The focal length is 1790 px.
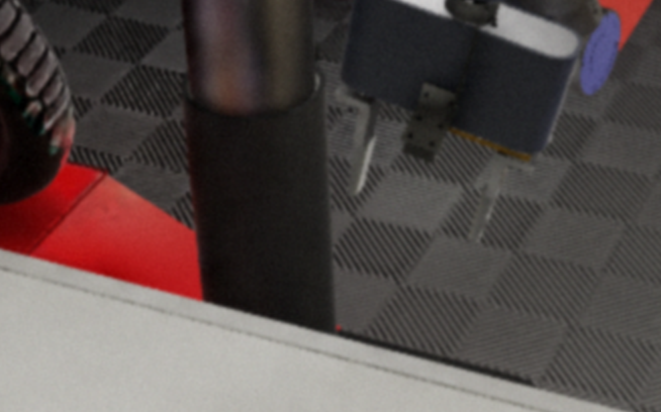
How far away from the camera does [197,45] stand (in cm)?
190.1

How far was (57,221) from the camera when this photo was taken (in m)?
3.09

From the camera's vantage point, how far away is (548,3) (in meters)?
1.32

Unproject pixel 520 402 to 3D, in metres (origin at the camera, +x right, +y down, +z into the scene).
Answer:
(0.146, 0.151, 1.364)

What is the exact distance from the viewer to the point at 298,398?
1.38 metres

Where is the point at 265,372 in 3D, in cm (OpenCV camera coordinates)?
(-5.1, 13.1, 140.7)

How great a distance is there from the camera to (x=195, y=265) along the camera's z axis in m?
3.14

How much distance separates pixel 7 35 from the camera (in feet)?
8.95

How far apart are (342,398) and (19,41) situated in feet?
4.92

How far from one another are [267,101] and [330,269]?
0.27 m

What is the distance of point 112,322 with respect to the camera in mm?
1468

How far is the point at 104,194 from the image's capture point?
318.0 cm

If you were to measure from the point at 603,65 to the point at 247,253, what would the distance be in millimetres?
657

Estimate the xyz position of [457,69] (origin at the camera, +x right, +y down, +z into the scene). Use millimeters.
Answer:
(87, -94, 1229)

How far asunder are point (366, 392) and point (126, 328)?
8.40 inches

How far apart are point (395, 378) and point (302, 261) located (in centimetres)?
65.2

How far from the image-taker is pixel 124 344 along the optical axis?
4.736 feet

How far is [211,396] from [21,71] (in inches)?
57.49
